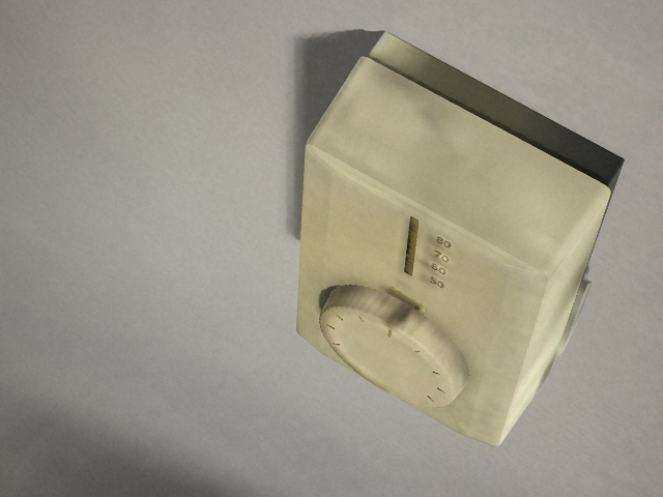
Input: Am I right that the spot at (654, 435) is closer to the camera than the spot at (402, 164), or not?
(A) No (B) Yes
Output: (A) No
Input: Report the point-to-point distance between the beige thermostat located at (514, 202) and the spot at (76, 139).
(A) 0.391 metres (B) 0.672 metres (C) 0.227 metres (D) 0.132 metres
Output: (C) 0.227 metres
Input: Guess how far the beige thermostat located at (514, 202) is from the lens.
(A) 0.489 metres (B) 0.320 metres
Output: (A) 0.489 metres
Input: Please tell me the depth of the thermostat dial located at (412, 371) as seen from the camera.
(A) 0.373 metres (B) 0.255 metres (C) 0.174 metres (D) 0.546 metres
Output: (D) 0.546 metres
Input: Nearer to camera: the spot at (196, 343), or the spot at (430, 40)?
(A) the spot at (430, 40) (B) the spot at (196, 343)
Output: (A) the spot at (430, 40)
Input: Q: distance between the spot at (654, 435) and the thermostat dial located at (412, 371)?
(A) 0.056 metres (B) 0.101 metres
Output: (B) 0.101 metres
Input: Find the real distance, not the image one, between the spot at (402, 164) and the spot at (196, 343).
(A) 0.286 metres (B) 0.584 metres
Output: (A) 0.286 metres
